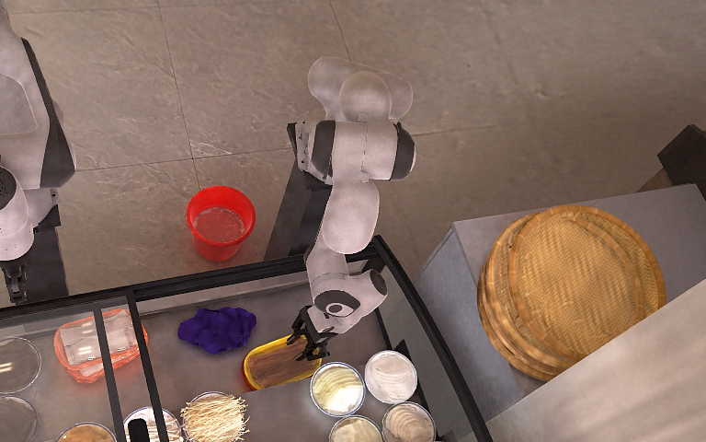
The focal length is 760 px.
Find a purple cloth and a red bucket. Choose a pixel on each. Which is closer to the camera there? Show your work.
Purple cloth: pixel (202, 330), depth ≈ 197.8 cm
Red bucket: pixel (215, 226), depth ≈ 280.8 cm
Comparison: 197.8 < 280.8
Closer to the camera: purple cloth
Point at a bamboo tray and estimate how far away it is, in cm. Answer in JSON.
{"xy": [554, 303], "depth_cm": 197.9}
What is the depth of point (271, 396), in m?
1.867
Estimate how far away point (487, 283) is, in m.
1.939
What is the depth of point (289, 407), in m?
1.864
